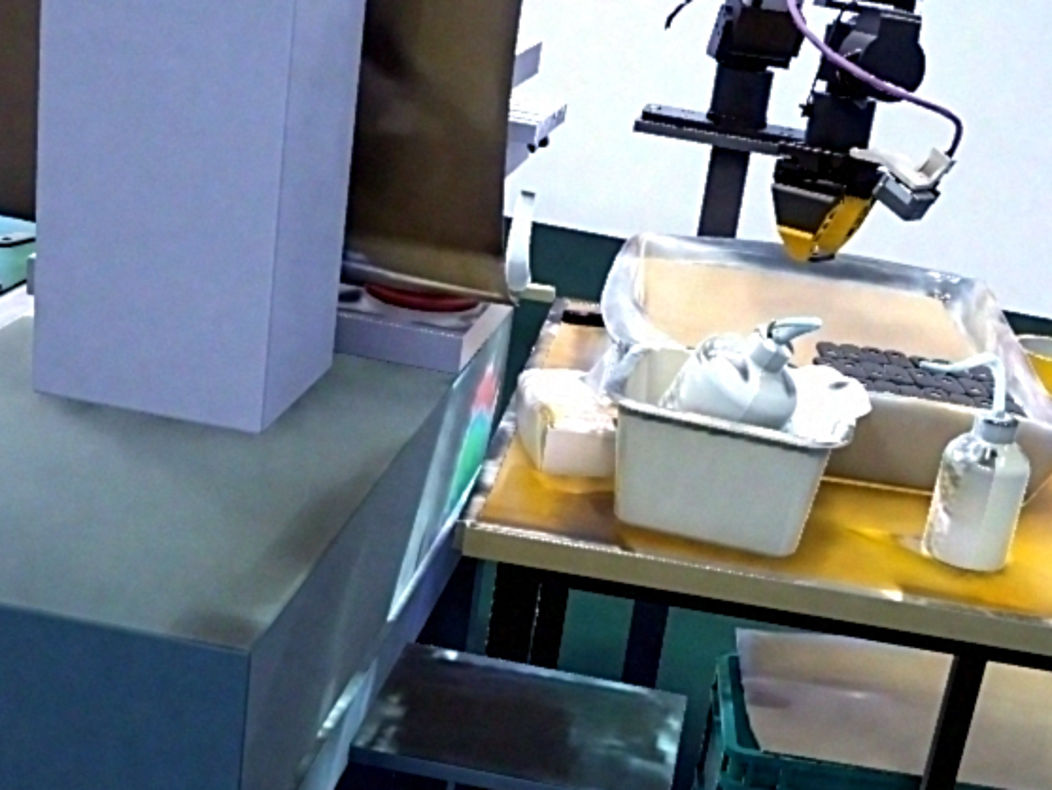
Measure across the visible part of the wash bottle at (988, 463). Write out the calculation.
Actual size ≈ 6.0 cm
Edge pixels: (940, 464), (1028, 463)
Size in pixels = √((1028 - 940)² + (464 - 463)²) = 88 px
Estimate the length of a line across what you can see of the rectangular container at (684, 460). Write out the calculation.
Actual size ≈ 14.1 cm
Edge pixels: (617, 418), (812, 503)
Size in pixels = √((812 - 617)² + (503 - 418)²) = 213 px
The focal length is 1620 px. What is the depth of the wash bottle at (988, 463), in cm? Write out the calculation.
Depth = focal length × actual size / size in pixels = 1620 × 6.0 / 88 = 110.5 cm
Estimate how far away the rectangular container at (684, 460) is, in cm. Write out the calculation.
Depth = focal length × actual size / size in pixels = 1620 × 14.1 / 213 = 107.2 cm
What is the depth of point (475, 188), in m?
1.051
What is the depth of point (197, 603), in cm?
73.7
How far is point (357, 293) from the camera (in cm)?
114.5
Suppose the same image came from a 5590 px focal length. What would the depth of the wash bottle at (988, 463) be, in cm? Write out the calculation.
Depth = focal length × actual size / size in pixels = 5590 × 6.0 / 88 = 381.1 cm
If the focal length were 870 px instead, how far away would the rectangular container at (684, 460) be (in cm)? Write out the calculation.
Depth = focal length × actual size / size in pixels = 870 × 14.1 / 213 = 57.6 cm
